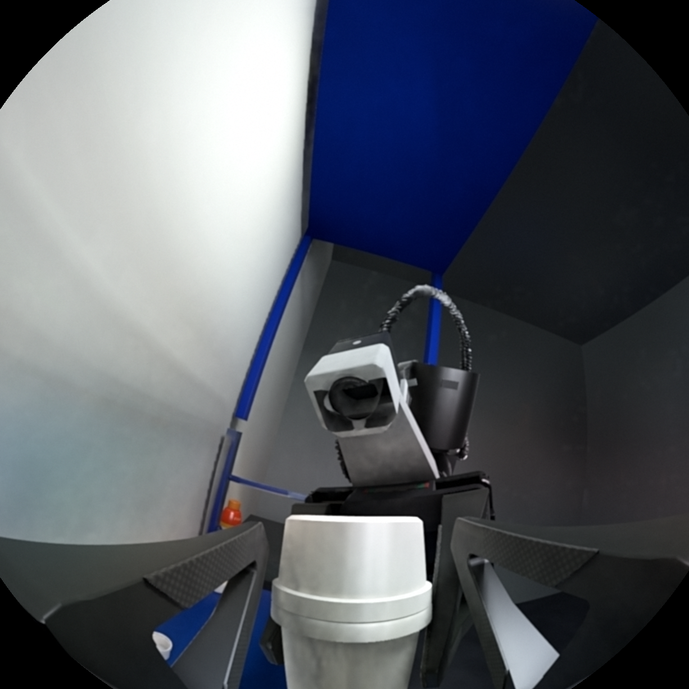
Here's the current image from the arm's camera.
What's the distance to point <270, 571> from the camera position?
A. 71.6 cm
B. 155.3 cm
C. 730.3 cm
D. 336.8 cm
A
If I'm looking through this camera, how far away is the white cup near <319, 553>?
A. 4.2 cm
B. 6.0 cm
B
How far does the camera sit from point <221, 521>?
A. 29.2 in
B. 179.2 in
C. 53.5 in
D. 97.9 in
A
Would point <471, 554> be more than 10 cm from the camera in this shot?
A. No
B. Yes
A
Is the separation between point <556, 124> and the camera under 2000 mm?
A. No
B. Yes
B
